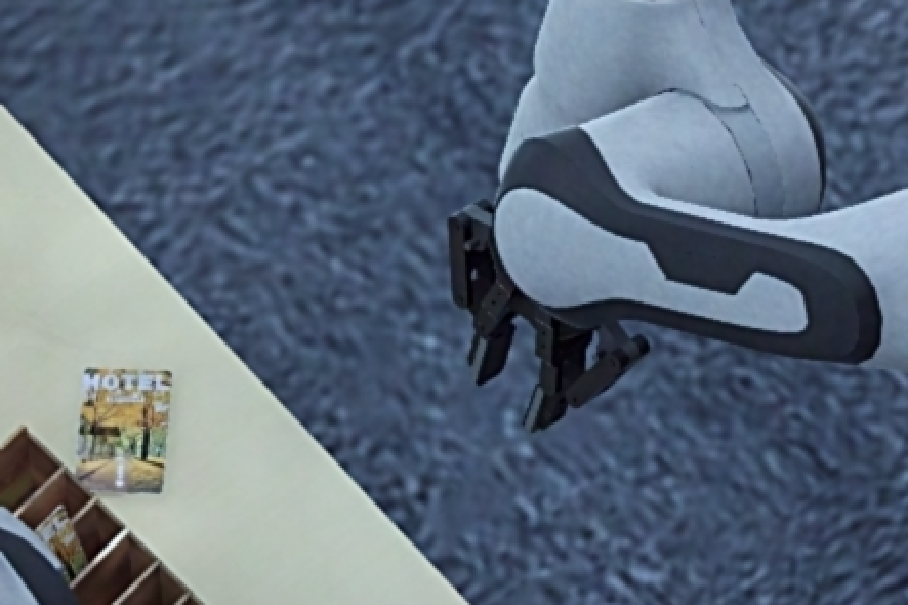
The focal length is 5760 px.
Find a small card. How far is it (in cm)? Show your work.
Location: (138, 446)
Edge pixels: (78, 427), (167, 434)
Apparent size = √((167 − 78)² + (434 − 427)²) = 89 px
Real size ≈ 5.4 cm
Depth = focal length × real size ÷ apparent size = 5760 × 5.4 ÷ 89 = 349.5 cm
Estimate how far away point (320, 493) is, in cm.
346.4
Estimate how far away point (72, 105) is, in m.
4.475
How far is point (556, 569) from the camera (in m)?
4.274
